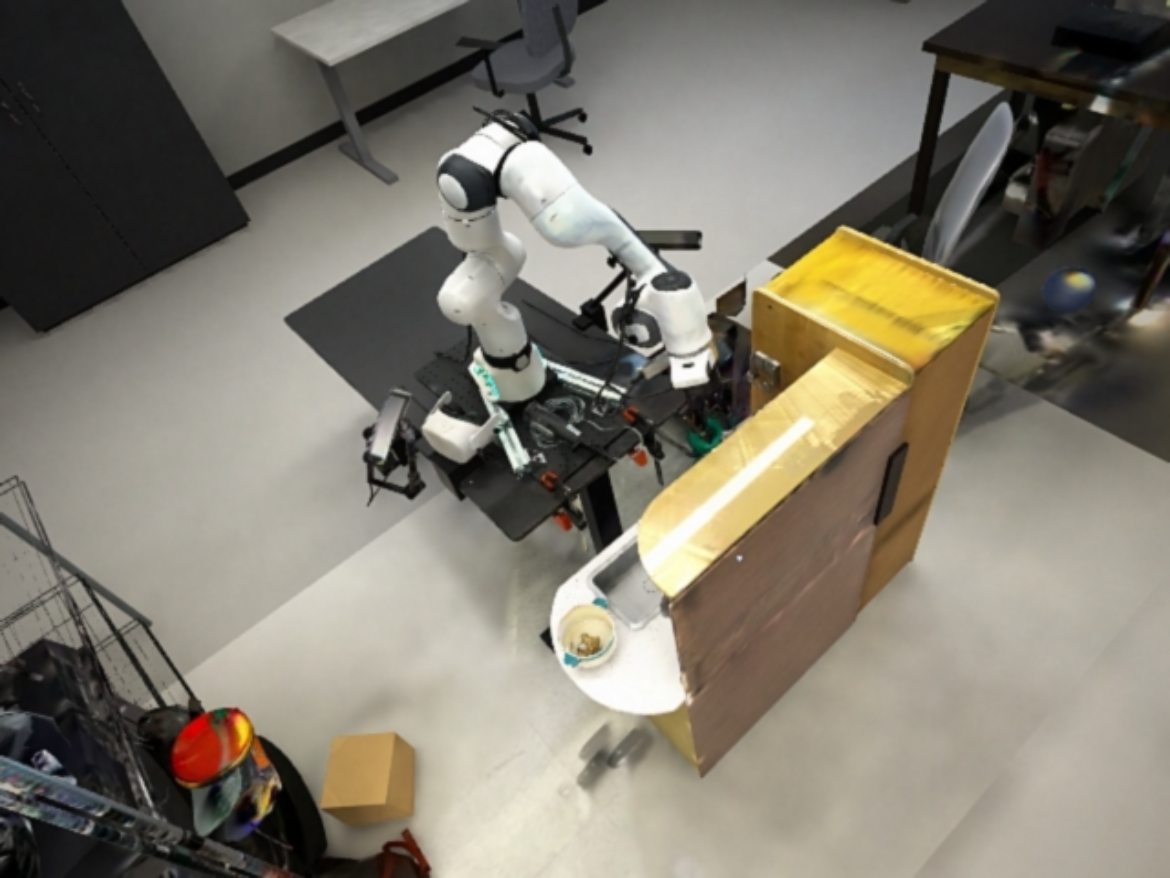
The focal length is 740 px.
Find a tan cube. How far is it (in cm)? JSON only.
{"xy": [362, 772], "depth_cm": 191.1}
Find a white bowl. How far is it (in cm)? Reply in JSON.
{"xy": [567, 633], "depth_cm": 163.1}
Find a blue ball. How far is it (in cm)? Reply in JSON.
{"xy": [1063, 297], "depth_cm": 264.9}
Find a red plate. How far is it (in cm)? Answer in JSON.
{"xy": [225, 736], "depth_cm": 157.0}
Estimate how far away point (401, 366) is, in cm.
209.5
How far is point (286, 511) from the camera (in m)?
2.758
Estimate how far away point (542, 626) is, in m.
2.284
